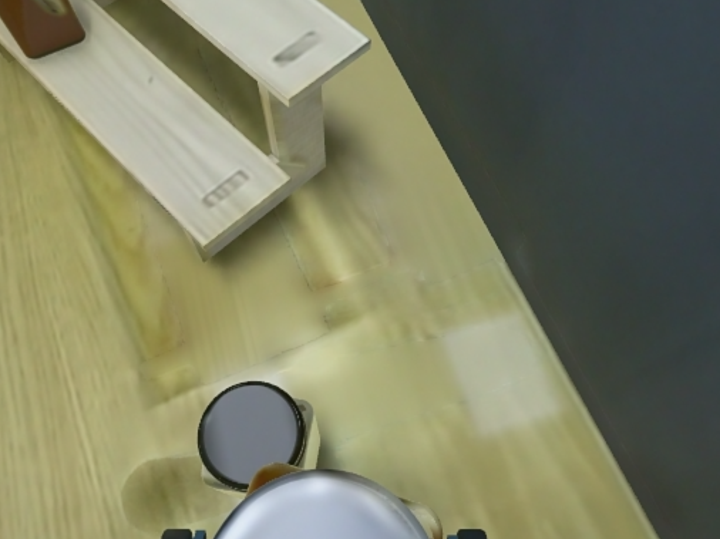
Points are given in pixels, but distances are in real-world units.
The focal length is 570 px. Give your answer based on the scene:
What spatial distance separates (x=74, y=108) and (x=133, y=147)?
5.1 centimetres

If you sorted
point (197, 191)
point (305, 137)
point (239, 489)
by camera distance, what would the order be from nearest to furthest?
point (239, 489), point (197, 191), point (305, 137)

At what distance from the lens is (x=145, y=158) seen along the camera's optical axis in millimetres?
345

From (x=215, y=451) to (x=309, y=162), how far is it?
22.0 centimetres

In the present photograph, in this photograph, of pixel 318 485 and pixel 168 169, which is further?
pixel 168 169

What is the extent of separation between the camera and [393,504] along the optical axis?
100 millimetres

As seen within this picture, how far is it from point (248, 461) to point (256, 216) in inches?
7.81

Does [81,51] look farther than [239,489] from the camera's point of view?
Yes

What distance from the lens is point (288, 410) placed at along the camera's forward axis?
0.736 ft

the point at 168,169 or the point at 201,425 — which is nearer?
the point at 201,425

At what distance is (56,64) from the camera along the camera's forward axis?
1.232 feet

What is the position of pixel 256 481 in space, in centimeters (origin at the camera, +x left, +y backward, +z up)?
(2.2, -12.0, -4.5)

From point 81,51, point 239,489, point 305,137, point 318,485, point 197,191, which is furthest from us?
point 81,51

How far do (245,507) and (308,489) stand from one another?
0.01 metres

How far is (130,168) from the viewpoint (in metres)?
0.34

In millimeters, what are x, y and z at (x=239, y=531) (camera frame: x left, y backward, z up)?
(21, -97, -46)

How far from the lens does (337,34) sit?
1.005ft

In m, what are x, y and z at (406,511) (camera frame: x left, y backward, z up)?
(-0.008, -0.100, -0.043)

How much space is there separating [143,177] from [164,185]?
0.01 metres

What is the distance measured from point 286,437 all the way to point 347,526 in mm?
126

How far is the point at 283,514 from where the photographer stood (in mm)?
99

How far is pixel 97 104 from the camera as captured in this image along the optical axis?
36.2cm

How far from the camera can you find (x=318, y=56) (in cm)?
29.9
